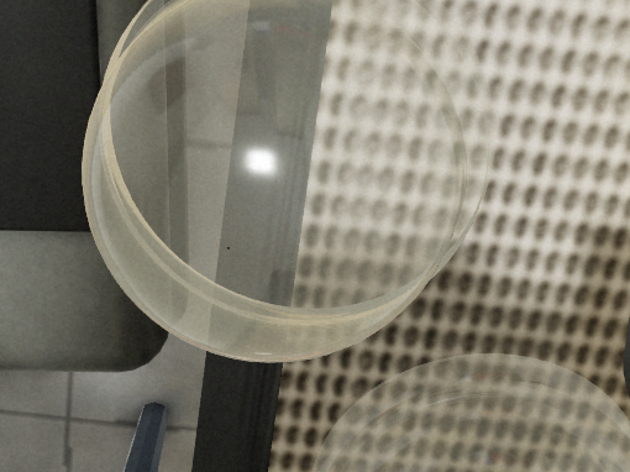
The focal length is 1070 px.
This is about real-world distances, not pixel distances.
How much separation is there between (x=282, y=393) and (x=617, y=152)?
0.080m

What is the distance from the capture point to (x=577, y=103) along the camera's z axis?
0.191 metres

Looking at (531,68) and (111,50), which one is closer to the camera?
(531,68)

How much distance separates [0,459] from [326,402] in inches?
36.79

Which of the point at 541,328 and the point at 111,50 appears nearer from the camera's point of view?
the point at 541,328

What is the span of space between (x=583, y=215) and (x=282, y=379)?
67 millimetres

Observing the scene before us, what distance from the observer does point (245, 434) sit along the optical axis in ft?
0.730

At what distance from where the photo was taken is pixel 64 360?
80.7 centimetres

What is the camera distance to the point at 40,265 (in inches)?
30.24

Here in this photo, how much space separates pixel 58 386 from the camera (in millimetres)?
1039

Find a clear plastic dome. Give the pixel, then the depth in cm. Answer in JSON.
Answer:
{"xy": [237, 89], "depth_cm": 14.5}

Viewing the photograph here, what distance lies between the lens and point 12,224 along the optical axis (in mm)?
745

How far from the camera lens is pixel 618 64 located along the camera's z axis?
0.617 ft

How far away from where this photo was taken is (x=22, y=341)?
79.6cm

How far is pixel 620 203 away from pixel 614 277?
1.6 cm

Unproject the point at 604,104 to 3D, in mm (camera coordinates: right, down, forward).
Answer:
(52, -23, 191)

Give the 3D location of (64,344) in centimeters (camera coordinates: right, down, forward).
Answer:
(-18.6, 8.1, 79.8)
